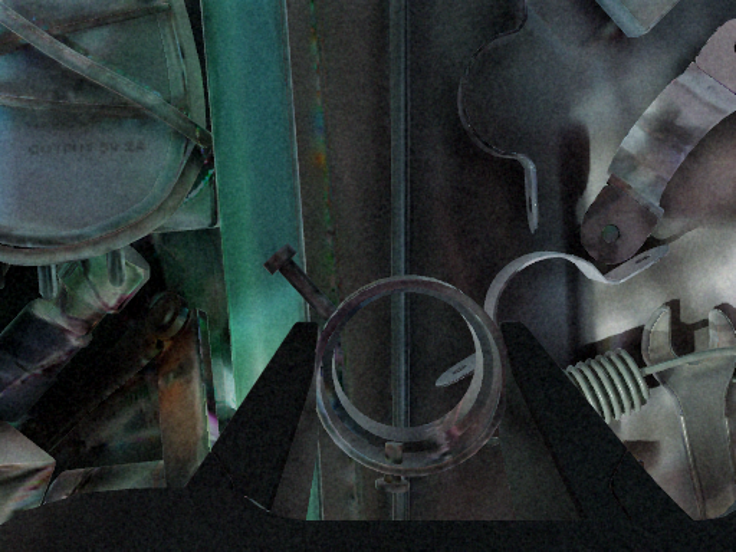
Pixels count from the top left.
Quick one: depth of the coil spring at (621,381)? (Unit: mm)
=> 231
Tell me how far it is between the coil spring at (621,381) and the rusty brown strip at (183,378). (Unit: mm)
=> 122
Is the spot at (144,383) less than 500 millimeters away from where the picture was taken? Reply YES or NO.
=> YES
How much distance separates the camera from the grey metal ring at (426,444)? (Unit: mm)
=> 143
What depth does the camera see the spot at (403,114) at? (Unit: mm)
=> 235
From where this photo was taken, how far away is the rusty brown strip at (183,378)? (Unit: mm)
=> 223
Tell me which of the spot at (679,513) and the spot at (177,245) sits nearer to the lens.
=> spot at (679,513)
